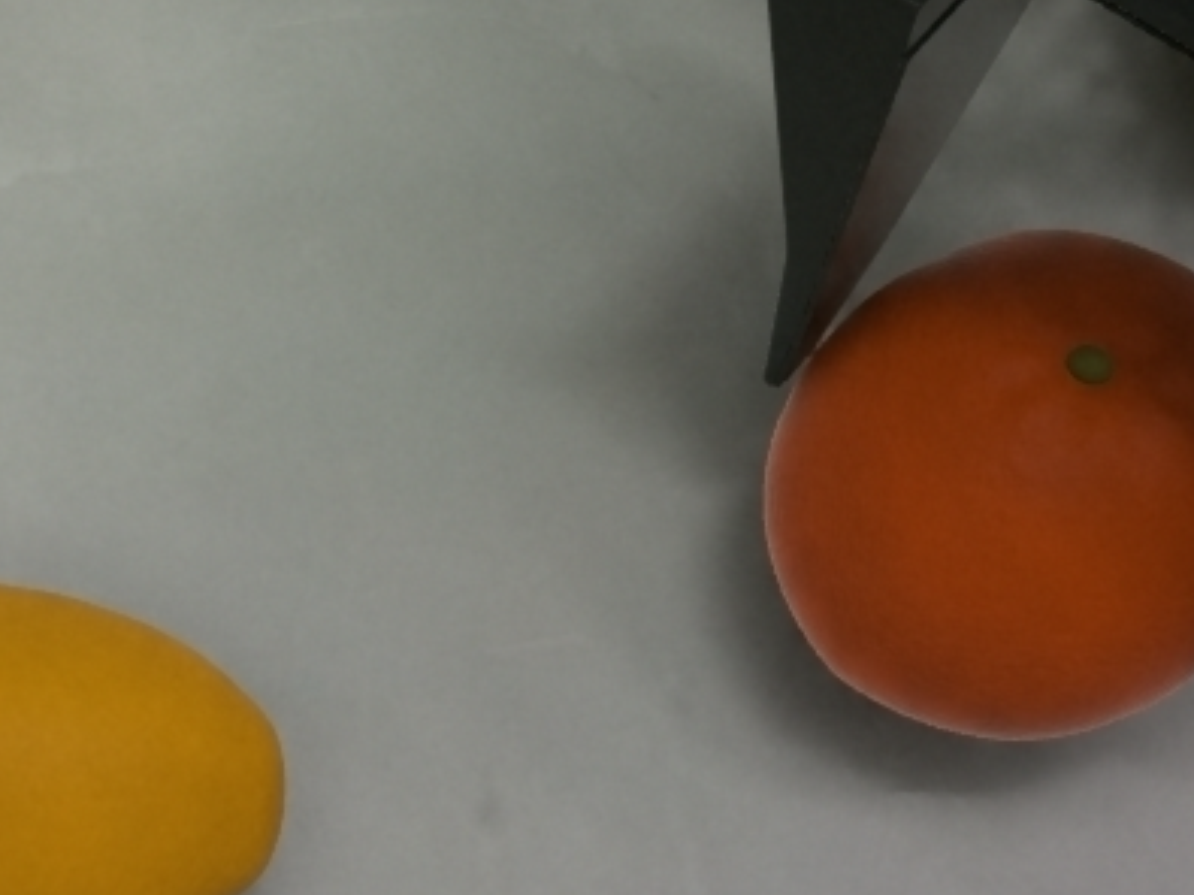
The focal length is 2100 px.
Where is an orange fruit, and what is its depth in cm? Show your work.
Position in the image: (962, 427)
Endpoints: (1026, 230), (1026, 740)
Span in the image = 740 - 230 = 510 px
Physical span ≈ 7.3 cm
Depth = focal length × physical span / span in the image = 2100 × 7.3 / 510 = 30.1 cm
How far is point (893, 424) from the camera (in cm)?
29.0
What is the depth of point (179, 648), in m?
0.28
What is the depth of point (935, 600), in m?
0.29
